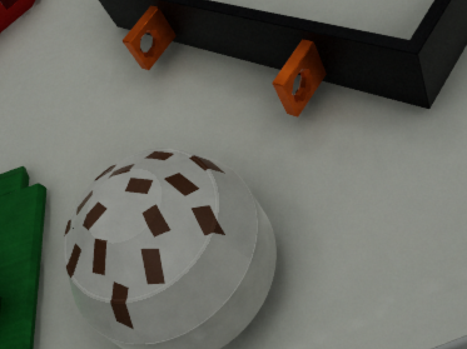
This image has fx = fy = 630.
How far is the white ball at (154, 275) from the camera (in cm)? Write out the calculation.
Actual span: about 4.6 cm
Edges: (110, 340), (229, 166)
Span in the image = sqrt((229 - 110)^2 + (340 - 166)^2) = 211 px
Distance = focal length * actual span / span in the image = 630 * 4.6 / 211 = 13.7 cm
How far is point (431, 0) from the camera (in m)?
0.189
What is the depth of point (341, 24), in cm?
19.8
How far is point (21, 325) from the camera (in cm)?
17.1
